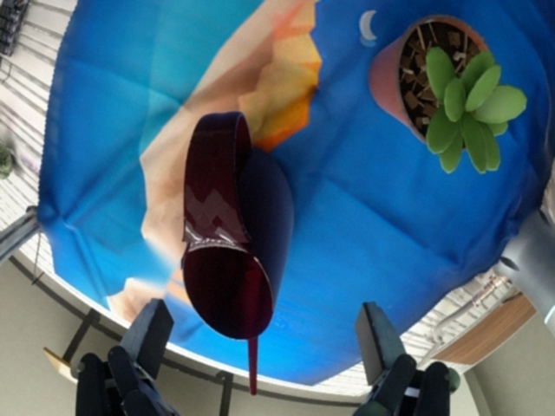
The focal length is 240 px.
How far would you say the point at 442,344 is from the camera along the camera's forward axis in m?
0.502

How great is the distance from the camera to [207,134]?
0.481ft

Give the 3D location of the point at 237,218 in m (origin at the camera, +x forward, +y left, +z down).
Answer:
(0.144, 0.024, 0.006)

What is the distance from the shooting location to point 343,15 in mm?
190

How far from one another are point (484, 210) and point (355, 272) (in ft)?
0.766

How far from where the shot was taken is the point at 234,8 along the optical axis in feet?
0.619

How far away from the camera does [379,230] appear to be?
0.313 meters

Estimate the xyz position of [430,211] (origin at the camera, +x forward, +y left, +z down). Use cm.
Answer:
(29.7, -21.7, 0.4)

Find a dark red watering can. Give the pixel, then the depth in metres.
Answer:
(228, 282), 0.287 metres

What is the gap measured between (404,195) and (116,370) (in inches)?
12.91

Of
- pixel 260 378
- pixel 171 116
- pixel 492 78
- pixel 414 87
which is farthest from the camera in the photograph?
pixel 260 378

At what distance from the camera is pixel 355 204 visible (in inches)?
11.53

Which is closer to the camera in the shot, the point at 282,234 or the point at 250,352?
the point at 282,234

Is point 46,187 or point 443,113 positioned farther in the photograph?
point 46,187

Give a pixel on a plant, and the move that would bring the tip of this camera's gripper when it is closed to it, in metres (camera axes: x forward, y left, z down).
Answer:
(454, 100), offset (-0.047, -0.085, -0.088)

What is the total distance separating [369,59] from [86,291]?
0.667 m

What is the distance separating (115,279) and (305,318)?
0.366m

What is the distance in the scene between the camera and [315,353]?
18.53 inches

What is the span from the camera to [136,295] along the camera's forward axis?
15.55 inches
